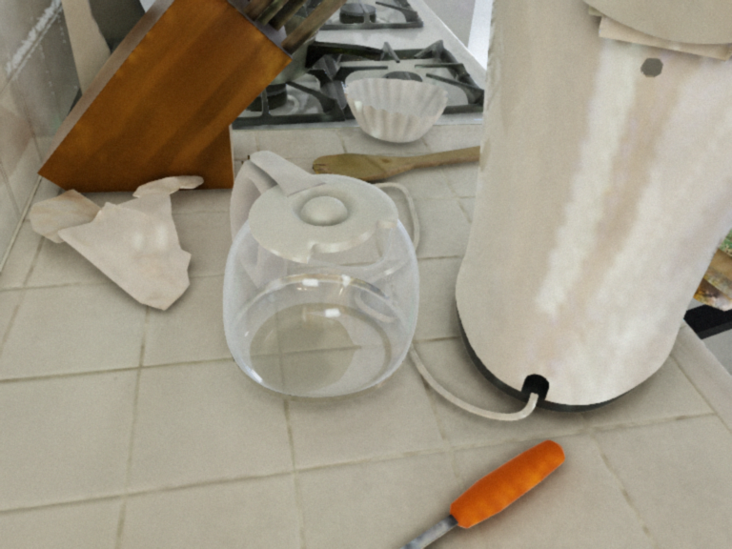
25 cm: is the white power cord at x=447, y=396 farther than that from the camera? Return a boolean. true
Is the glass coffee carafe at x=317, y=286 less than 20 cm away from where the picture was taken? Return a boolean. false
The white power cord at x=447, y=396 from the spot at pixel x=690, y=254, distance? about 19.6 cm
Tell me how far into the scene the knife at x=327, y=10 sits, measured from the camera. about 59.8 cm
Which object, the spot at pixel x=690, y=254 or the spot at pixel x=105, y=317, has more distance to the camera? the spot at pixel x=105, y=317
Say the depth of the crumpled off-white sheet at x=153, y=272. about 55.0 cm
